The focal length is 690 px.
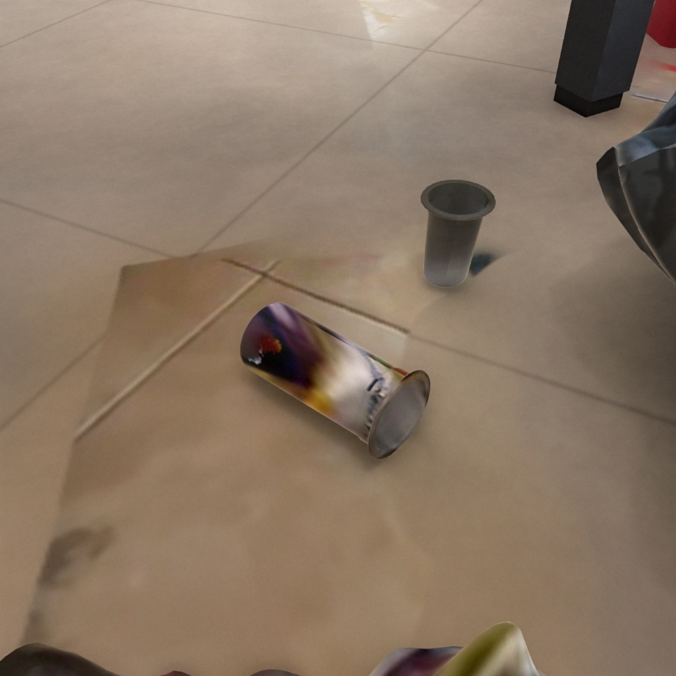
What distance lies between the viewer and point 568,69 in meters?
0.551

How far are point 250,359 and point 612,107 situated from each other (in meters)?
0.410

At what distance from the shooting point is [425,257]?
0.389 m

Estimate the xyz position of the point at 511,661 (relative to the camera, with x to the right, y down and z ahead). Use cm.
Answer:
(3.4, 6.4, 13.4)

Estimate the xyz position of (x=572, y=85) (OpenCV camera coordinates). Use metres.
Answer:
(0.189, -0.204, 0.552)

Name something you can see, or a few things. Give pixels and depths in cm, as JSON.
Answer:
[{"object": "cup", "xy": [367, 386], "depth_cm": 29.0}]

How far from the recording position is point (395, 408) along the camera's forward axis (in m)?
0.319

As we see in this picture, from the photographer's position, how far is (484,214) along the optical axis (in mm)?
353

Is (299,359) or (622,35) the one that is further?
(622,35)

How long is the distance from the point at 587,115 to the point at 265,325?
1.229 ft

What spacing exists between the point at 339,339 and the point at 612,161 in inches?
5.95

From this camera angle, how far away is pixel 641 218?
303 mm

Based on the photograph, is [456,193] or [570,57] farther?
[570,57]

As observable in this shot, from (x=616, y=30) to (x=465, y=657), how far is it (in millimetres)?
504

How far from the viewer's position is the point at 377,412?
0.917 ft

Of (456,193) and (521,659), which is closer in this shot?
(521,659)

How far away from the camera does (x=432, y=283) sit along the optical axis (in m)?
0.394

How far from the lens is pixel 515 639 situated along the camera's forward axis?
13.6cm
